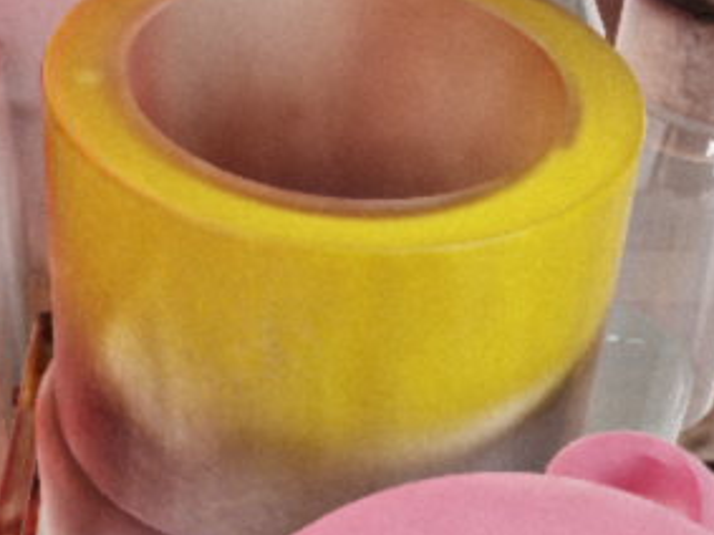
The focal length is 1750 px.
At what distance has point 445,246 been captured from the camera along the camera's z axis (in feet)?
0.886

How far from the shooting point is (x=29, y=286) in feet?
1.869

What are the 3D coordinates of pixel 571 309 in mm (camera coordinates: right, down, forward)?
(36, 7, 296)

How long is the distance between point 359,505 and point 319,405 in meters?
0.103

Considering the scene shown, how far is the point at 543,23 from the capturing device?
32.8cm

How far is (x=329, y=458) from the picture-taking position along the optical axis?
11.47 inches

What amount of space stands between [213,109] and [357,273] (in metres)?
0.084

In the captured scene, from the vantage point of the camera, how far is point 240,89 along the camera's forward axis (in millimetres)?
344

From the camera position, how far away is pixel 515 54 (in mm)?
329

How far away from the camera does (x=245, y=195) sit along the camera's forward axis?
10.84 inches

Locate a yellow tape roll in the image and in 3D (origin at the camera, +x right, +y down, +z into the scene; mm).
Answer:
[311,316], at (-7, 8, 274)

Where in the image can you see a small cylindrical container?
[705,41]

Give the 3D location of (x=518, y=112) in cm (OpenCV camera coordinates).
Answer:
(3.1, -2.9, 33.3)

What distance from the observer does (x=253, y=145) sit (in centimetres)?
35.3
